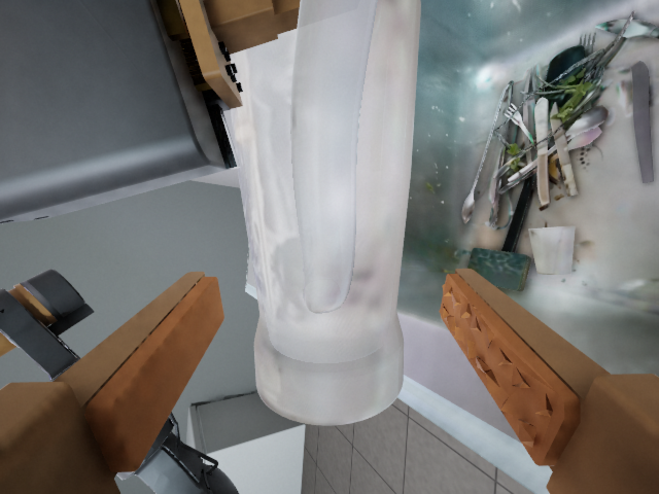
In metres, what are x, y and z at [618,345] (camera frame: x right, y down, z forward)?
(0.291, 0.099, 0.277)

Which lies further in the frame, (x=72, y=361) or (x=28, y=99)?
(x=72, y=361)

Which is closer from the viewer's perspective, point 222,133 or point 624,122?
point 222,133

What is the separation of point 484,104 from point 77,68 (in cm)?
69.4

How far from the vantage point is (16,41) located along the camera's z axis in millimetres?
82

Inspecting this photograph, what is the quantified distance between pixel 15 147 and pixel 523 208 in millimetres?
628

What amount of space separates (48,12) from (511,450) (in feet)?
1.31

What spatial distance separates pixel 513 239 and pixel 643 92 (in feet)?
0.86

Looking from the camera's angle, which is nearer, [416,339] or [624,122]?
[416,339]

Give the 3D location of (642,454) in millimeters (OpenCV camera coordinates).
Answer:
(30, 20, 26)

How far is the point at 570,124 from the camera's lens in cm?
46.7

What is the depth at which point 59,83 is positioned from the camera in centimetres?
8.6

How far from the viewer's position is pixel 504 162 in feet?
1.81

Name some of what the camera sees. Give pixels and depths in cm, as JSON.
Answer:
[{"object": "small white cup", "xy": [551, 253], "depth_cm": 43.6}, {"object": "dark green sponge", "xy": [497, 262], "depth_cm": 52.8}, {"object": "table knife", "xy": [644, 116], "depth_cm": 39.0}]

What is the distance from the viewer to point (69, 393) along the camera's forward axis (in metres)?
0.03

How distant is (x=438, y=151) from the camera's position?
0.56m

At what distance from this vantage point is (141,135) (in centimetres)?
9.1

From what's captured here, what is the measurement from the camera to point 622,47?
0.41 metres
